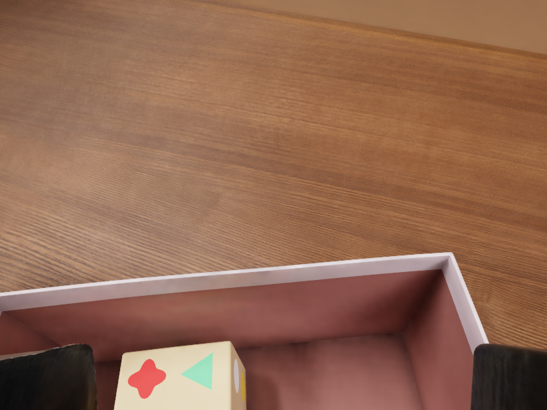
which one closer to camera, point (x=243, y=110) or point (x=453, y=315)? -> point (x=453, y=315)
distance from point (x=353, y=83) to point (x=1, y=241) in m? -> about 0.326 metres
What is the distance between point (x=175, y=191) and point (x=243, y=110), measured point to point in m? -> about 0.108 metres
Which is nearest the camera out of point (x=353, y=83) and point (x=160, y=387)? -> point (x=160, y=387)
